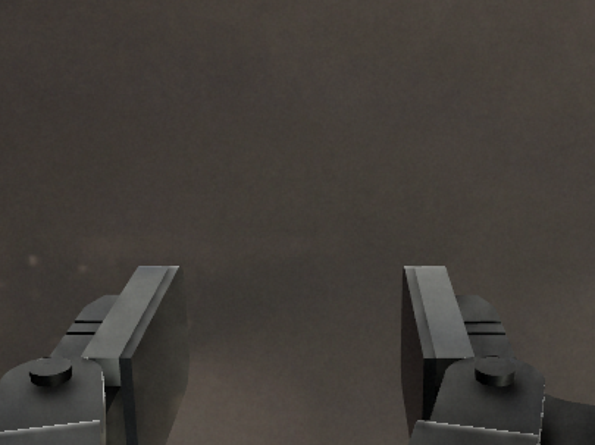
depth reading for the spot at <420, 88> - 13 inches
depth at the spot at <266, 250> - 14 inches
distance camera to the spot at <384, 290> - 14 inches
